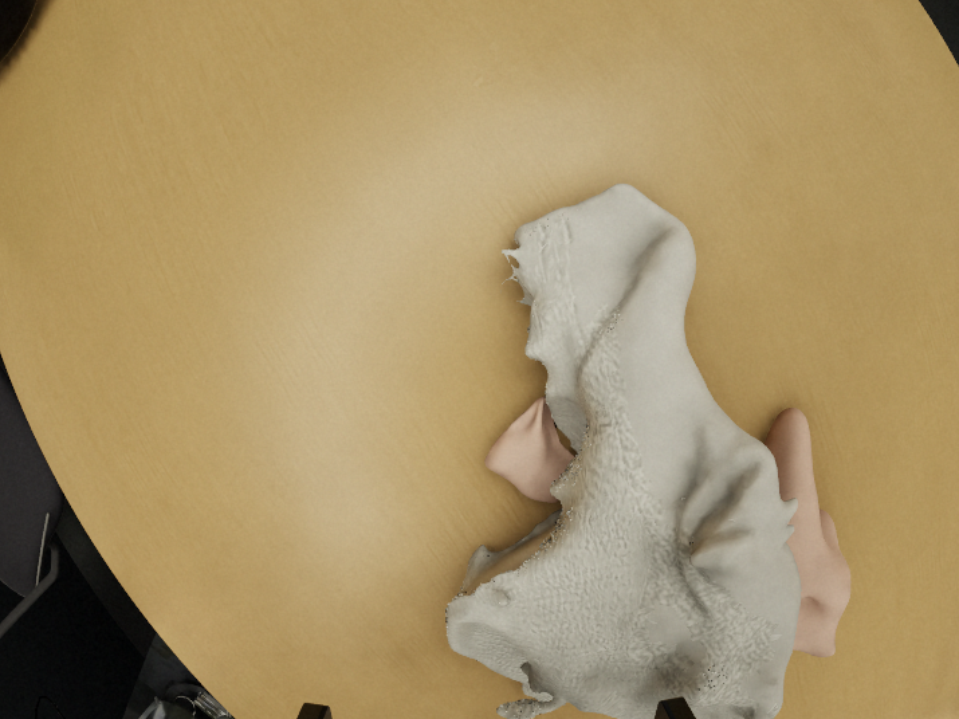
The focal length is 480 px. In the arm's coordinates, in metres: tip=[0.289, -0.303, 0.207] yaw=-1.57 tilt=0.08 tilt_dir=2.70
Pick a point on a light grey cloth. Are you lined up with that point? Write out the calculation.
Light grey cloth: pixel (657, 523)
Spot straight below the gripper: (492, 493)
Gap right in the picture ≈ 0.071 m
Gap up in the picture ≈ 0.019 m, ignoring height (the point only appears below the landing spot because of the viewpoint)
Picture right, in the arm's axes = (cos(yaw), sin(yaw)) = (cos(-1.57), sin(-1.57)) = (0.001, -1.000)
Picture up, in the arm's axes = (-sin(yaw), cos(yaw)) = (1.000, 0.001)
Move = gap right × picture right + gap up × picture up = 0.071 × (0.001, -1.000) + 0.019 × (1.000, 0.001) = (0.019, -0.071) m
New position = tip + move = (0.289, -0.303) + (0.019, -0.071) = (0.308, -0.374) m
Distance to move = √(0.019² + (-0.071)²) = 0.073 m
Lined up (within 0.02 m)? 0.073 ≥ 0.02, so no
